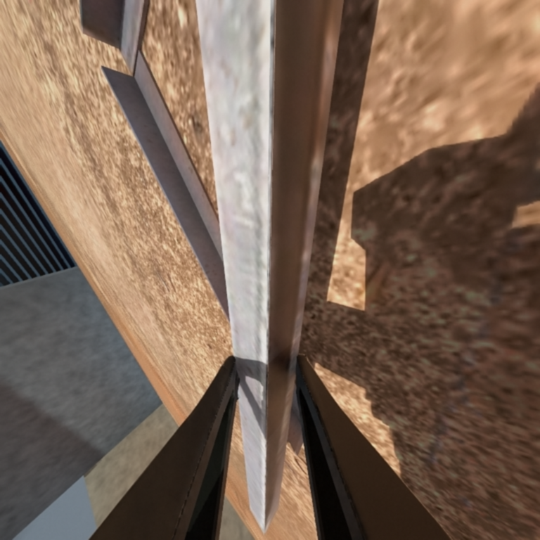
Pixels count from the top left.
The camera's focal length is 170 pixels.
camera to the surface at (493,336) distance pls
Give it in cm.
~7.3 centimetres
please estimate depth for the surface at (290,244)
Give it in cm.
~5.3 centimetres
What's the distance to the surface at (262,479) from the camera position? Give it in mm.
~122 millimetres
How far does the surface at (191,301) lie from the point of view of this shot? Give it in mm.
~275 millimetres
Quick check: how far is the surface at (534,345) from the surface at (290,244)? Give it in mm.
~105 millimetres
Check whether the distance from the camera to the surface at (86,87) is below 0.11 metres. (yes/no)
no
